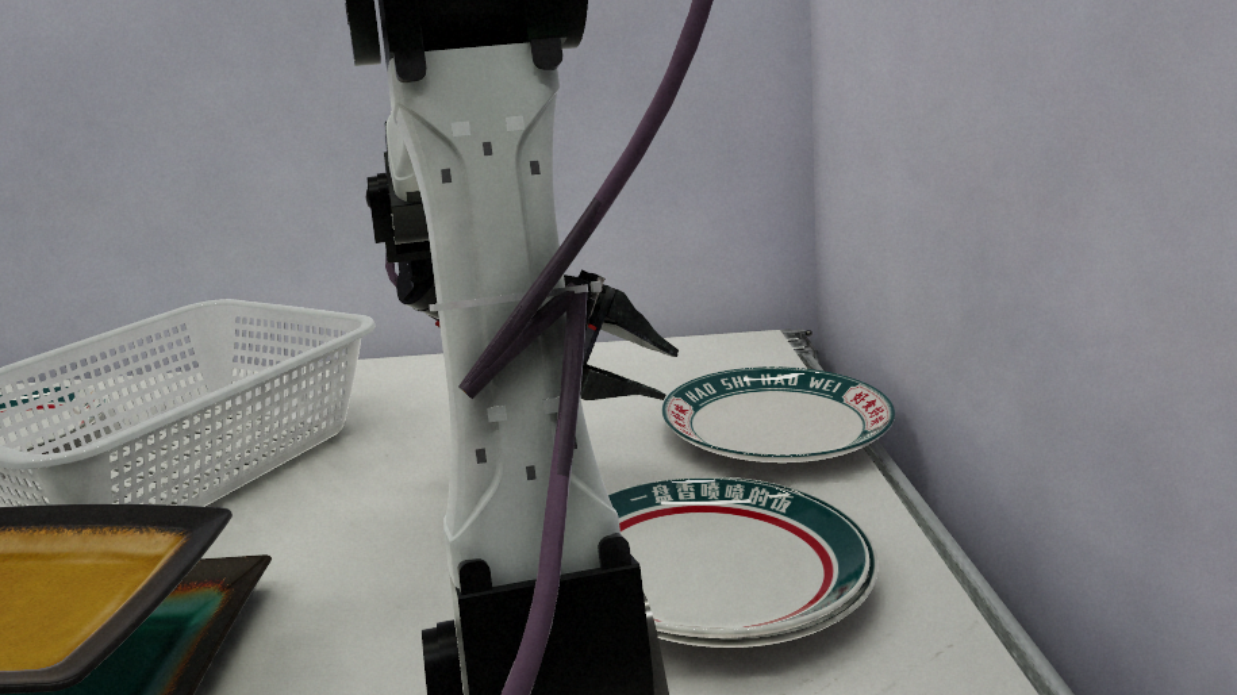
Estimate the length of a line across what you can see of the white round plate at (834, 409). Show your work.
Actual span ≈ 19.9 cm
Opposite edges: (662, 414), (894, 414)
Apparent span = 894 − 662 = 232 px
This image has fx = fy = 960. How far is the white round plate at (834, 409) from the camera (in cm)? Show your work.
Distance = focal length × actual span / apparent span = 960 × 19.9 / 232 = 82.3 cm
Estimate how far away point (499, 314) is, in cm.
34.6
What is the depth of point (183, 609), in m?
0.65
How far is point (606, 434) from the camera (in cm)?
88.8
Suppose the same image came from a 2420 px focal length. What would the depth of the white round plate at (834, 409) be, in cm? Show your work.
Distance = focal length × actual span / apparent span = 2420 × 19.9 / 232 = 207.6 cm
